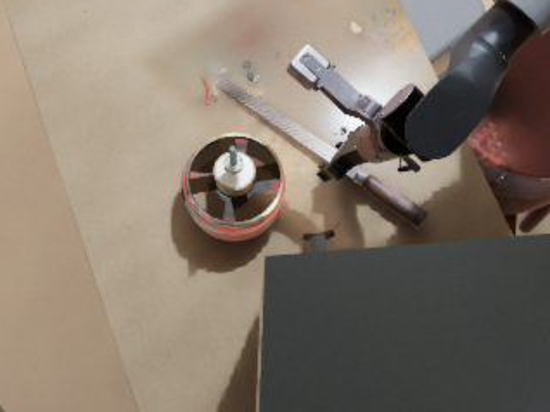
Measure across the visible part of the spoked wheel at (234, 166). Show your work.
Real size ≈ 13.9 cm
Edges: (234, 133), (234, 228)
Size in the image = 228 − 133 = 95 px
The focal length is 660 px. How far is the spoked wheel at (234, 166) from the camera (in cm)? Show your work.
Distance = focal length × real size ÷ size in the image = 660 × 13.9 ÷ 95 = 96.6 cm
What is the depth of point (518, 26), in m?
0.74
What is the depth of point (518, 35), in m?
0.74
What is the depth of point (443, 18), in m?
1.73
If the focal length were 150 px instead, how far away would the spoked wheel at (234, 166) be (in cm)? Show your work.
Distance = focal length × real size ÷ size in the image = 150 × 13.9 ÷ 95 = 21.9 cm
